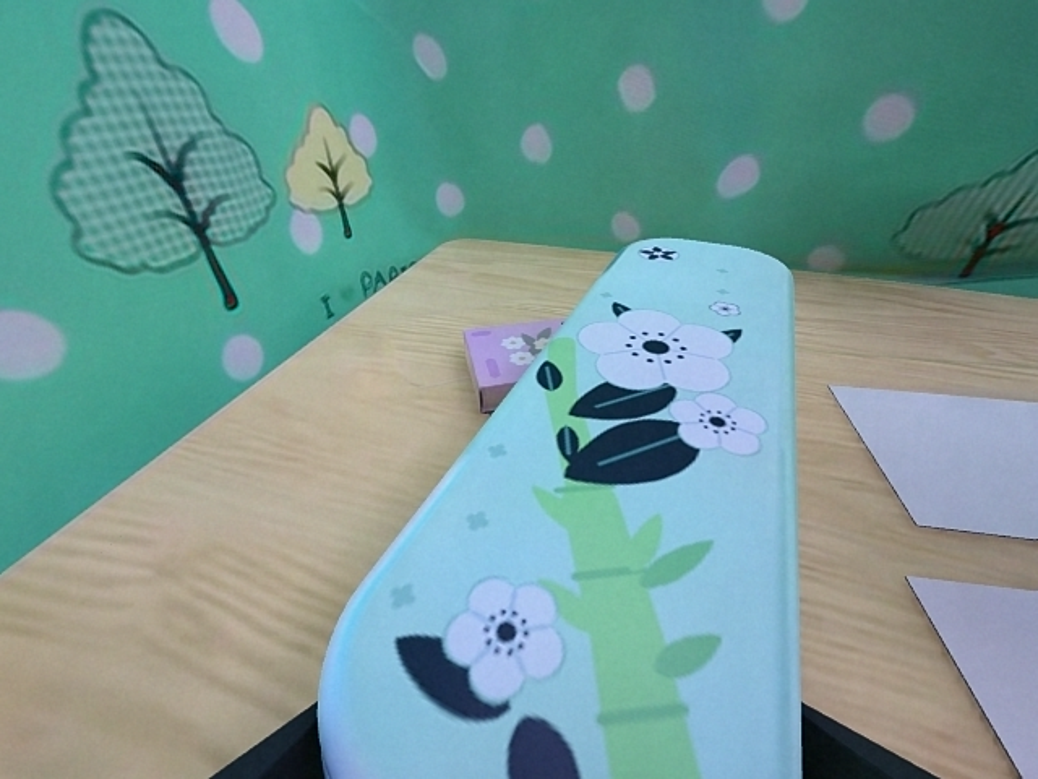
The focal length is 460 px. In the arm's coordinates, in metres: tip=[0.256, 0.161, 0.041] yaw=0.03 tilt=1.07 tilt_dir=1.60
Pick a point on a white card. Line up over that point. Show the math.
White card: at (983, 458)
Where the gripper would land: (553, 745)
Gap right in the image ≈ 0.190 m
Gap up in the image ≈ 0.108 m
Image right, in the arm's axes = (cos(yaw), sin(yaw)) = (cos(0.03), sin(0.03)) = (1.000, 0.030)
Image up, in the arm's axes = (-sin(yaw), cos(yaw)) = (-0.030, 1.000)
Move = gap right × image right + gap up × image up = 0.190 × (1.000, 0.030) + 0.108 × (-0.030, 1.000) = (0.187, 0.114) m
Target = tip + move = (0.256, 0.161) + (0.187, 0.114) = (0.443, 0.275) m
Length of the move = √(0.187² + 0.114²) = 0.219 m
Lined up already (within 0.02 m)? 0.219 ≥ 0.02, so no
